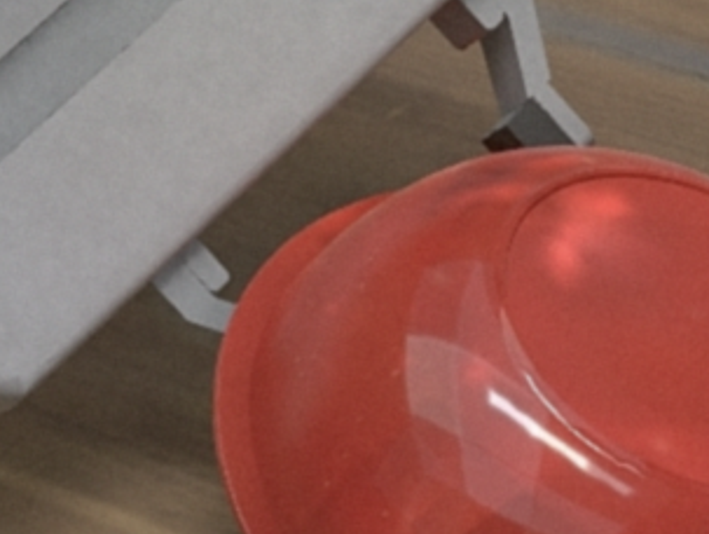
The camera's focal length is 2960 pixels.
### distance camera the point at (455, 36)
(in centimeters)
about 67.0 centimetres

### How far is the point at (338, 347) from where the picture was taken? (in centimeters)
about 58.0 centimetres

### From the camera, how far is the red bowl at (635, 361)? (in centimeters)
about 57.3 centimetres

### At what distance from the camera does the point at (537, 450) appear? (in centimeters)
about 55.4 centimetres

### Is the point at (373, 258) nearer to the camera than the point at (71, 364), or the other way round?
the point at (373, 258)

### Find out if the point at (101, 439) is farther than 30 centimetres from the camera
yes

### distance camera the point at (691, 343)
(in centimeters)
about 58.2 centimetres

